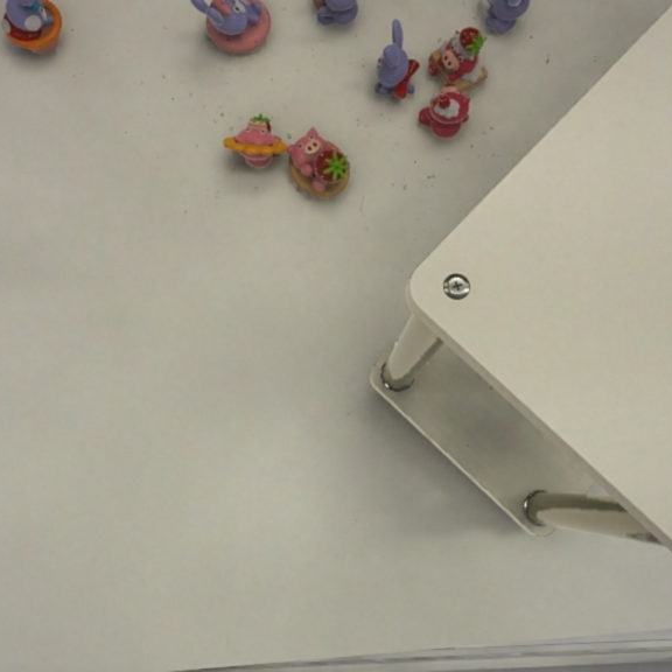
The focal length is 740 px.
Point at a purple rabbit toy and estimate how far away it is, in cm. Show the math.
Location: (21, 18)
Edge pixels: (1, 26), (61, 26)
Apparent size = 61 - 1 = 60 px
Real size ≈ 5.4 cm
Depth = focal length × real size / apparent size = 740 × 5.4 / 60 = 66.6 cm
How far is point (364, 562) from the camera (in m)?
0.655
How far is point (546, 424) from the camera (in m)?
0.338
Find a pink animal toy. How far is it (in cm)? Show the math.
Location: (319, 176)
Edge pixels: (292, 144), (343, 190)
Apparent size = √((343 - 292)² + (190 - 144)²) = 69 px
Real size ≈ 6.4 cm
Depth = focal length × real size / apparent size = 740 × 6.4 / 69 = 68.6 cm
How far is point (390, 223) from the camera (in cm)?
71.9
